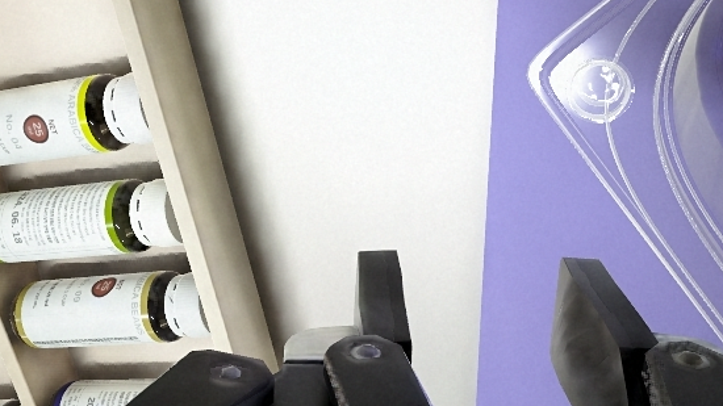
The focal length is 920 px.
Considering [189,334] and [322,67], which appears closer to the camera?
[322,67]

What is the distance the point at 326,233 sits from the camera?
0.299 metres

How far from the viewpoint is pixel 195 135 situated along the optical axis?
28.5 cm

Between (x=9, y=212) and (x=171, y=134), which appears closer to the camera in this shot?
(x=171, y=134)

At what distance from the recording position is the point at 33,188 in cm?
32.8

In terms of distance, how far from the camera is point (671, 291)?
26.7 centimetres

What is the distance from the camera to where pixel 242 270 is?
306mm

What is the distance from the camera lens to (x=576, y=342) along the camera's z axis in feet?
0.510

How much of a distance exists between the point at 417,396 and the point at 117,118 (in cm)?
18.6

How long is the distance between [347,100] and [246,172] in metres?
0.045

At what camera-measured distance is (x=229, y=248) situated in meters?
0.299

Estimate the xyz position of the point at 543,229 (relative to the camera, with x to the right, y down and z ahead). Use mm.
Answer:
(54, 8, 272)

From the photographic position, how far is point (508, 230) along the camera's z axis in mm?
276

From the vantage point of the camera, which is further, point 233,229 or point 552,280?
point 233,229

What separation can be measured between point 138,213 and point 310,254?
5.7 centimetres

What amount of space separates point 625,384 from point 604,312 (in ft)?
0.047

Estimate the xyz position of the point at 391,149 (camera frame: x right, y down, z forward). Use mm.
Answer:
(9, -16, 281)
